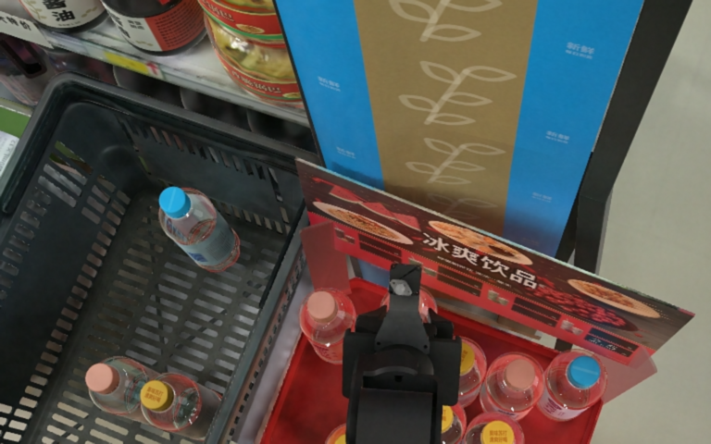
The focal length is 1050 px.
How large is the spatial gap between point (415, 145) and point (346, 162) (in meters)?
0.075

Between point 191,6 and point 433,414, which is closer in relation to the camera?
point 433,414

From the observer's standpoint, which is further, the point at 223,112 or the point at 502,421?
the point at 223,112

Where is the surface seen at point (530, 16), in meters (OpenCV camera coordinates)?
(0.096, -0.112, 0.571)

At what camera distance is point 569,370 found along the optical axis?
100.1cm

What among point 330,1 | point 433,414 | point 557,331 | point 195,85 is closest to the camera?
point 330,1

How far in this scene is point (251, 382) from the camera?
1237 millimetres

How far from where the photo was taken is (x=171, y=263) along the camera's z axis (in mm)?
1292

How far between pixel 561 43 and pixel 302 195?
1.830 ft

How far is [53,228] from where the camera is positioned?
45.97 inches

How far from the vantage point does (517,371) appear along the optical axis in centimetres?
100.2

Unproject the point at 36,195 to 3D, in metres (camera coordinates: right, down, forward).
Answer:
(-0.366, -0.030, 1.201)

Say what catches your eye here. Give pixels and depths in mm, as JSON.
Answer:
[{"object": "shopping basket", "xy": [60, 254], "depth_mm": 1196}, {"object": "blue capped bottle", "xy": [205, 233], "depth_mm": 1139}, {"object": "red display stand", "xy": [496, 275], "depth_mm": 909}]

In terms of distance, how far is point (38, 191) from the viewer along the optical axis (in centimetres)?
120.2

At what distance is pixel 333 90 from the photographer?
27.98 inches

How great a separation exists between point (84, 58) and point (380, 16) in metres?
0.744

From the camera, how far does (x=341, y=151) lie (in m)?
0.834

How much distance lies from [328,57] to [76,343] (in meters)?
0.738
